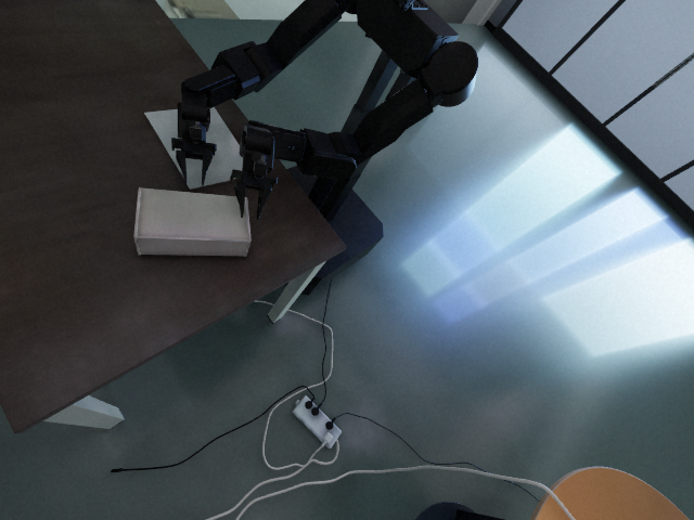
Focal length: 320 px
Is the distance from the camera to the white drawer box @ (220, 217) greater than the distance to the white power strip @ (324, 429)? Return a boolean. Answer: false
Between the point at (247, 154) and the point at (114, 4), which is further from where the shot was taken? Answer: point at (114, 4)
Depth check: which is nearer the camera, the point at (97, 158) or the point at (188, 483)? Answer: point at (97, 158)
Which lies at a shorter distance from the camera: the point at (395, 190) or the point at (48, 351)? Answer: point at (48, 351)
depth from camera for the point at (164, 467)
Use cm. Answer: 113.0
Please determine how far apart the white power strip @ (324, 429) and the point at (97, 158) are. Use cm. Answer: 127.5
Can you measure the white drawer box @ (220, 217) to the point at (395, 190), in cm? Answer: 180.1
